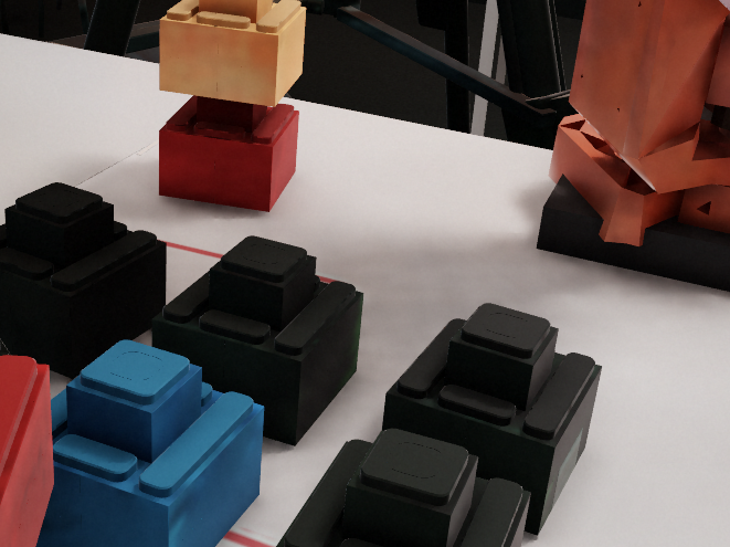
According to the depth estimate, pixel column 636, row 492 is 224 millimetres from the camera.
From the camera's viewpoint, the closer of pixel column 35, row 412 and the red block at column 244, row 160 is pixel column 35, row 412.
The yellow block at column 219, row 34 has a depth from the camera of 305 millimetres.
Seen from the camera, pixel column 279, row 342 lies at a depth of 220 millimetres.
